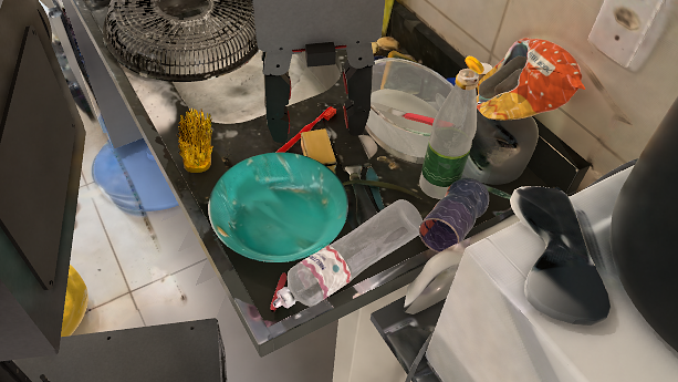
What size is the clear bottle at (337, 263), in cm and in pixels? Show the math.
True size ≈ 23.0 cm
Edges: (292, 294), (417, 210)
Size in pixels = √((417 − 292)² + (294 − 210)²) = 151 px
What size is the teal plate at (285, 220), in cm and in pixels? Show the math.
True size ≈ 22.1 cm
Edges: (208, 207), (348, 207)
Size in pixels = 348 − 208 = 140 px
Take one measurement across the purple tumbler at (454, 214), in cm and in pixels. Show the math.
True size ≈ 13.0 cm
Edges: (429, 247), (479, 182)
Size in pixels = √((479 − 429)² + (247 − 182)²) = 82 px
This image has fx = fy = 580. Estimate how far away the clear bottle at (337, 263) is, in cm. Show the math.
Depth = focal length × true size / size in pixels = 580 × 23.0 / 151 = 88.3 cm
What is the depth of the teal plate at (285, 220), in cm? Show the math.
Depth = focal length × true size / size in pixels = 580 × 22.1 / 140 = 91.6 cm
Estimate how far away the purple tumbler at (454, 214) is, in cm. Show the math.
Depth = focal length × true size / size in pixels = 580 × 13.0 / 82 = 92.0 cm
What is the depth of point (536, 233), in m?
0.63
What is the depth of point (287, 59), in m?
0.84
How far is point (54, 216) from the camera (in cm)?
59.9
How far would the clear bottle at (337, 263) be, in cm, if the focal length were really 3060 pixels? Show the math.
Depth = focal length × true size / size in pixels = 3060 × 23.0 / 151 = 466.1 cm
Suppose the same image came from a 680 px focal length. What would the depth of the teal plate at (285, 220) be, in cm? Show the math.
Depth = focal length × true size / size in pixels = 680 × 22.1 / 140 = 107.3 cm
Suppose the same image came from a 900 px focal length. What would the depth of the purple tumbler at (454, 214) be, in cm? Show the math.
Depth = focal length × true size / size in pixels = 900 × 13.0 / 82 = 142.7 cm
